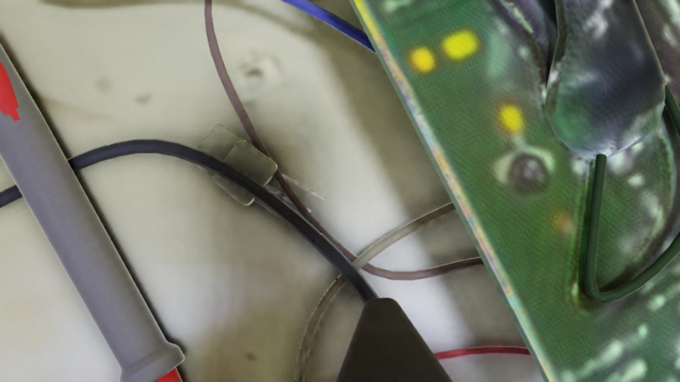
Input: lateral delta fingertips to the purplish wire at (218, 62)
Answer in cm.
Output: left: 3.3
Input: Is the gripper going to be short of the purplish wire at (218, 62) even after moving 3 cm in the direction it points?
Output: yes
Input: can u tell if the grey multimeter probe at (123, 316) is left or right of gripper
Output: left
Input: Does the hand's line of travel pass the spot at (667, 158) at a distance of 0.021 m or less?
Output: no
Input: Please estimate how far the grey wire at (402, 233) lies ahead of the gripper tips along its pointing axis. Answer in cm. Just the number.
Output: 3.5
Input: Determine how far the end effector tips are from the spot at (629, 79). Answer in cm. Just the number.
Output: 5.5
